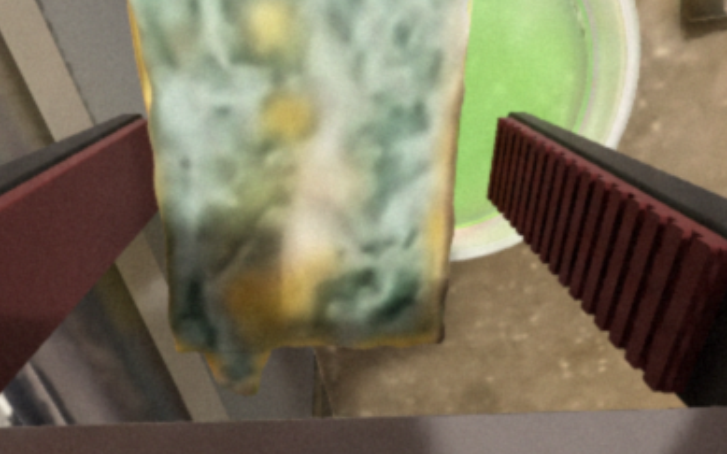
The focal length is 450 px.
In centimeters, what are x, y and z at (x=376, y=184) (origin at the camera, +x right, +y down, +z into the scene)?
(0.3, -1.0, 10.2)

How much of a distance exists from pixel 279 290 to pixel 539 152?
0.07 meters

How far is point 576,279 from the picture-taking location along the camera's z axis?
3.05 inches

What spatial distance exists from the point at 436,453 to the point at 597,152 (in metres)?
0.07

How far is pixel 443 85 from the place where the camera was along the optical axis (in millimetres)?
97

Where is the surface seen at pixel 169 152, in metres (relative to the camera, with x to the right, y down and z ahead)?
(-0.043, -0.016, 0.097)

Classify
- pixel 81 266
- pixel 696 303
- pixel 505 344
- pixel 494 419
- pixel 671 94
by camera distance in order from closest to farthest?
pixel 494 419, pixel 696 303, pixel 81 266, pixel 671 94, pixel 505 344

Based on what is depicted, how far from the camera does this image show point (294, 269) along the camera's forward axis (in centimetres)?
11.1

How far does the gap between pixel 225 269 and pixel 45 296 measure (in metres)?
0.04

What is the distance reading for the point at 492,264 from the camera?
218mm

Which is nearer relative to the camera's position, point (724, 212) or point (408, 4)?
point (724, 212)

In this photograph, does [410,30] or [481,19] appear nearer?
[410,30]

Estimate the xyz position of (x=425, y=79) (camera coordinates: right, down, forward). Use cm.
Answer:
(1.3, -3.1, 9.6)

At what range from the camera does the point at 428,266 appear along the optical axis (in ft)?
0.36

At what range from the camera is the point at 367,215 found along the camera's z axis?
10.6cm

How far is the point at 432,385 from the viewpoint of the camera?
9.37 inches

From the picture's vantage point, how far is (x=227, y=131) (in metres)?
0.10

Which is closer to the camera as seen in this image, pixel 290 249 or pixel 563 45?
pixel 290 249

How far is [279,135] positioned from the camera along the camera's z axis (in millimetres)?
100

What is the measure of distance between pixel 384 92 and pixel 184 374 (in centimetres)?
11.3

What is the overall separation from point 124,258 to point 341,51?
90 mm

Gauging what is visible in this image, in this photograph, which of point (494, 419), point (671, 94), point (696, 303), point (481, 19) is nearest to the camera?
point (494, 419)

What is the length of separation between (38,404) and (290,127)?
0.386ft
